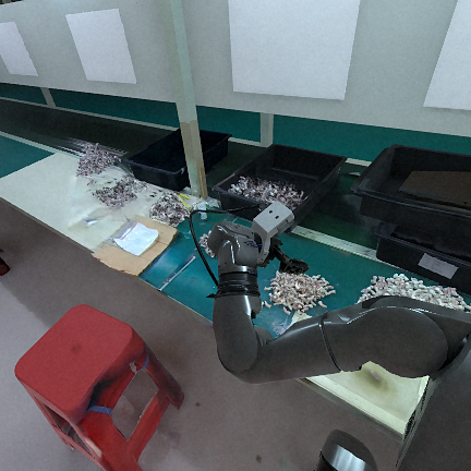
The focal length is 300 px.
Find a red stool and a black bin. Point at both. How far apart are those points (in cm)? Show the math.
Red stool: at (69, 354), depth: about 90.7 cm
Black bin: at (466, 201), depth: about 74.2 cm
Gap in the image plane: about 115.6 cm
Depth gap = 90.7 - 74.2 = 16.5 cm
Straight-line distance = sqrt(gap in the image plane^2 + depth gap^2) = sqrt(115.6^2 + 16.5^2) = 116.8 cm
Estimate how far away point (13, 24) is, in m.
1.283
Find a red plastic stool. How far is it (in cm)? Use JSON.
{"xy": [160, 411], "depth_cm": 114.0}
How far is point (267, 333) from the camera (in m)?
0.412
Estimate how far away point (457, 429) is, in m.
0.252
